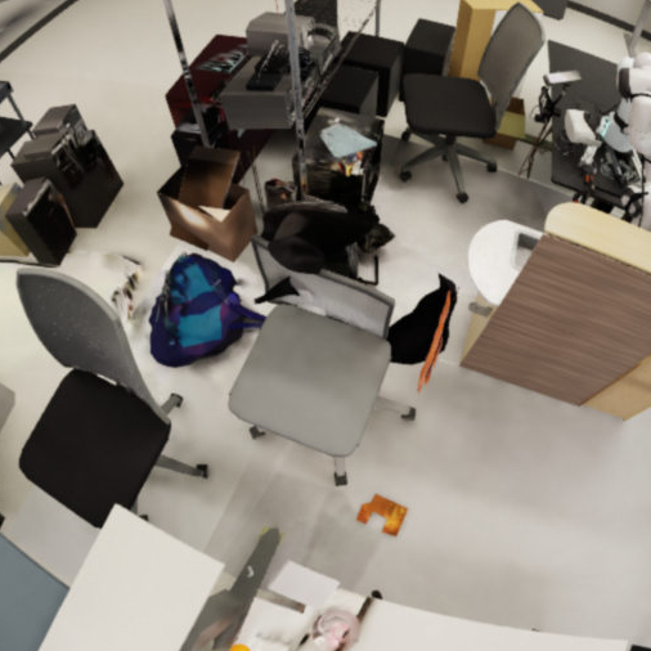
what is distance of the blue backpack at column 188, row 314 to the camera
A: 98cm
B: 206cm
B
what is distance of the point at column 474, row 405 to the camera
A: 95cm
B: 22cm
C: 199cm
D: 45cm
C
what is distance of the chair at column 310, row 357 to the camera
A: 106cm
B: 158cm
B
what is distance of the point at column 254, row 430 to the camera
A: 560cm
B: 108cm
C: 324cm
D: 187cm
D
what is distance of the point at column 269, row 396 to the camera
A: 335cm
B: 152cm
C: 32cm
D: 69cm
B
